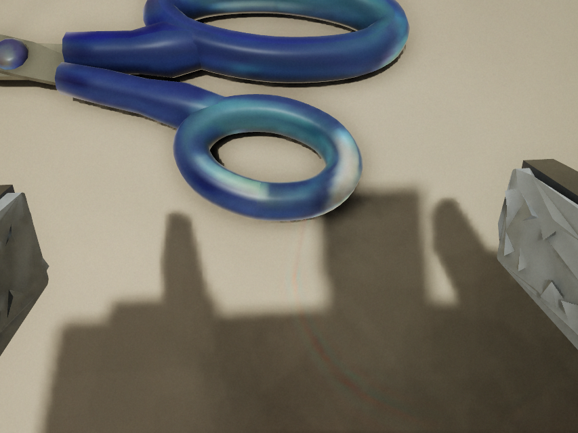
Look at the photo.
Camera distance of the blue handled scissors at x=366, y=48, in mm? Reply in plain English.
Looking through the camera, the blue handled scissors at x=366, y=48 is about 145 mm away.
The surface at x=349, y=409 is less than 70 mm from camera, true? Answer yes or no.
No.
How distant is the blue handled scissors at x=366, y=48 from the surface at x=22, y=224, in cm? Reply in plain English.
Between the surface at x=22, y=224 and the blue handled scissors at x=366, y=48, the distance is 11.2 cm.
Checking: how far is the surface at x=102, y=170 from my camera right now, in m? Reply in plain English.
From the lens, the surface at x=102, y=170 is about 0.145 m away.
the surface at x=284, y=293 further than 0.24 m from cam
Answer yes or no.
No.
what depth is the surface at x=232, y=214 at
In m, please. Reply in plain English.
Relative to the camera, the surface at x=232, y=214 sits at a depth of 0.143 m.
